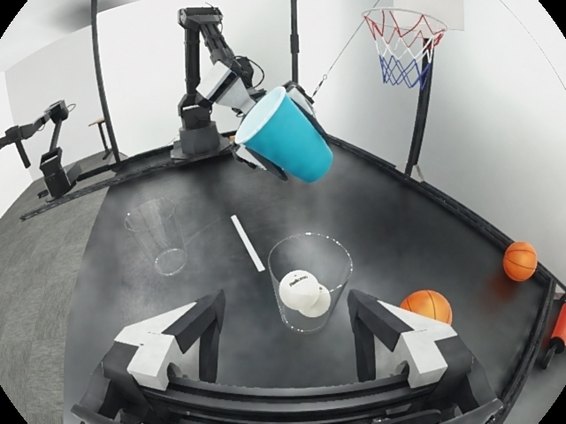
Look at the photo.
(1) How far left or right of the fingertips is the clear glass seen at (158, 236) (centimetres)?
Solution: 15.6 cm left
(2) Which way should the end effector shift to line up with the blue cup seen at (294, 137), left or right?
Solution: right
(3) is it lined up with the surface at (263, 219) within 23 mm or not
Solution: nope
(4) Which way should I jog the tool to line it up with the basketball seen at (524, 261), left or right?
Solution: right
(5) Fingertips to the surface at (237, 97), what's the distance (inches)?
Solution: roughly 12.1 in
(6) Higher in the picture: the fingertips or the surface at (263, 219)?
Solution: the surface at (263, 219)
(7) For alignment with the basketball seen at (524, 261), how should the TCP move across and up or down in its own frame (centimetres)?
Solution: 37.3 cm right / 3.5 cm down
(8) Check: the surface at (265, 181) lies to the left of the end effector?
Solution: yep
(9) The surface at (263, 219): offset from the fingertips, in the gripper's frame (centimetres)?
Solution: 3.6 cm left / 2.9 cm down / 26.2 cm forward
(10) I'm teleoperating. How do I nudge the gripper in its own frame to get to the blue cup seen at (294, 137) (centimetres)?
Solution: 1.0 cm right / 10.8 cm up / 14.2 cm forward
